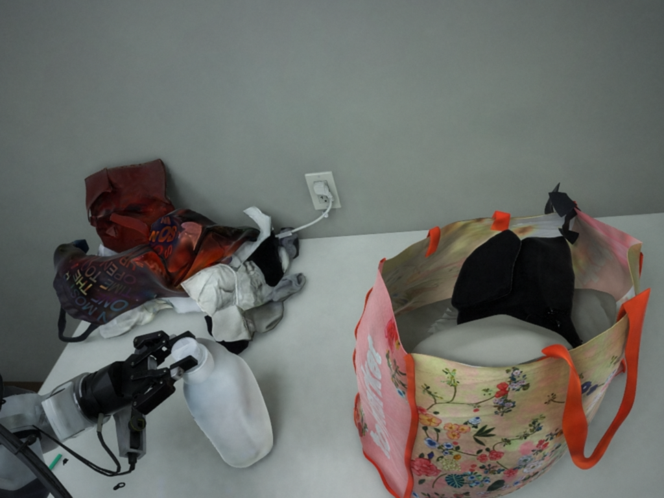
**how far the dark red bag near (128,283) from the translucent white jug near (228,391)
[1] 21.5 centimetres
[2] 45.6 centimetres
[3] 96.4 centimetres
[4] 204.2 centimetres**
[2] 45.6 centimetres

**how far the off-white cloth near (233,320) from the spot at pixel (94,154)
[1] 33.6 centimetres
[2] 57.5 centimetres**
[2] 57.5 centimetres

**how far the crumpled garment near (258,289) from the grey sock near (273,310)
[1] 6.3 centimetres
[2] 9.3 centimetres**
[1] 6.3 centimetres

